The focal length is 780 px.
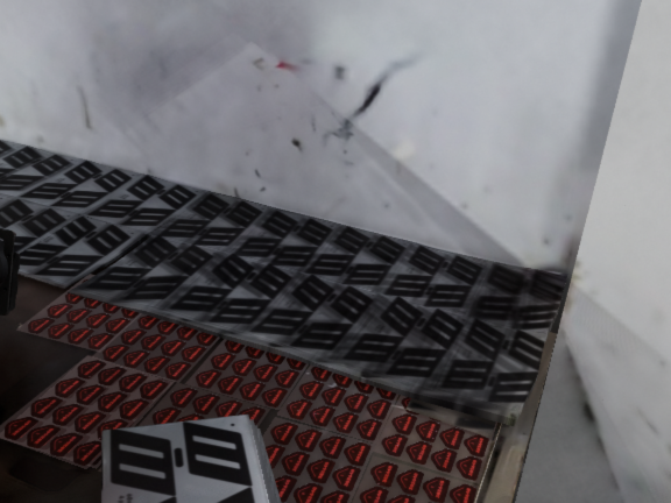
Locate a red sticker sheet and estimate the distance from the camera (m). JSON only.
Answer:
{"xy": [98, 328], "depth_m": 1.045}

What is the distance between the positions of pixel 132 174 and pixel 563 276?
803 millimetres

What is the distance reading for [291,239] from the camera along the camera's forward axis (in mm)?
1297

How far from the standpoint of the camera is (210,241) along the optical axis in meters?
1.270

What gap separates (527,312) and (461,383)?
0.701 feet

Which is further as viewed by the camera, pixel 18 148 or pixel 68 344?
pixel 18 148

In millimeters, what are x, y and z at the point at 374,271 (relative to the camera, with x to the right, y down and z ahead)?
(62, 32, 1221)

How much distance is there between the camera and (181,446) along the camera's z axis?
0.711m

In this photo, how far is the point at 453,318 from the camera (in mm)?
1111

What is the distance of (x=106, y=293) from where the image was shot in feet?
3.662

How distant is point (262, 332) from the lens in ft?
3.456

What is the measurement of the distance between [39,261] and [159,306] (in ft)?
0.743

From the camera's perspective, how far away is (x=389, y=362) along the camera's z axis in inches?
39.82

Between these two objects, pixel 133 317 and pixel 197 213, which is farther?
pixel 197 213

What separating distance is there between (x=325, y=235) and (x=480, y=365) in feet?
1.322

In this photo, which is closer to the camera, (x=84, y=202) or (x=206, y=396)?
(x=206, y=396)

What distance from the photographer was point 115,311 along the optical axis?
1.084 metres

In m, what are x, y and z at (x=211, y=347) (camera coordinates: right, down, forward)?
(-0.162, 0.126, 1.029)
